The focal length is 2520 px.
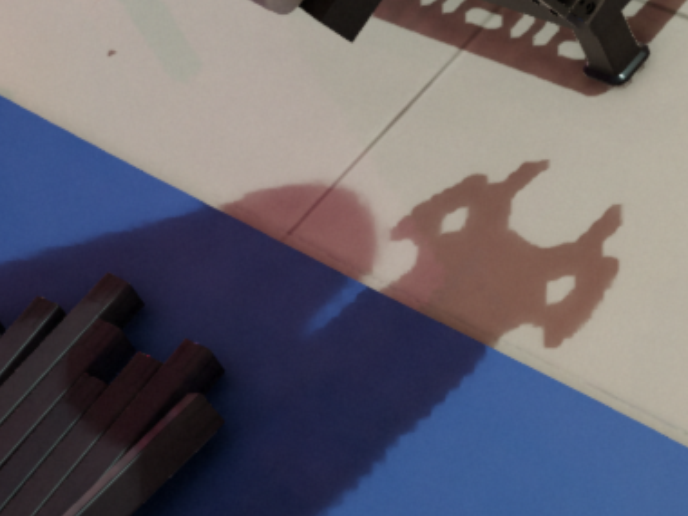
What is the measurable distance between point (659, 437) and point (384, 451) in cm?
14.8

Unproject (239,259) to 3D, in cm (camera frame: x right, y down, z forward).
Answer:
(-5.8, 0.1, 141.6)

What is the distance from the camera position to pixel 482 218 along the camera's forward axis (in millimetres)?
1369

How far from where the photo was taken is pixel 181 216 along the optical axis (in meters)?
1.460

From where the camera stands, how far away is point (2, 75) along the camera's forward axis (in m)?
1.628

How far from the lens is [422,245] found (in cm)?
137.4

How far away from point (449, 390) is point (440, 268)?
91 millimetres

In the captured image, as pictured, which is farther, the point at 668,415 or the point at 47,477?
the point at 47,477

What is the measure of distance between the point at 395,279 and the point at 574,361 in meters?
0.132

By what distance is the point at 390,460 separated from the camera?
4.181 ft

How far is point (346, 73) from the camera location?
1.493m

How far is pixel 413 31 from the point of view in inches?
58.81

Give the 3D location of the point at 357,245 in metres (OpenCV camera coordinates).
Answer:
(0.008, -0.007, 1.394)

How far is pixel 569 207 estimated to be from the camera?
1.348 m

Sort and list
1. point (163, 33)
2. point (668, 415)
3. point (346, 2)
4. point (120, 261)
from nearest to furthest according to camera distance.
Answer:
point (346, 2) < point (668, 415) < point (120, 261) < point (163, 33)

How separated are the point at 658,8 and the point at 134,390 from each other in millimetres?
366

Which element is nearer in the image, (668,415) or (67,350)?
(668,415)

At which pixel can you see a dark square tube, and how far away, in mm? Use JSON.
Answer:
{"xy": [140, 368], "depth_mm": 1359}
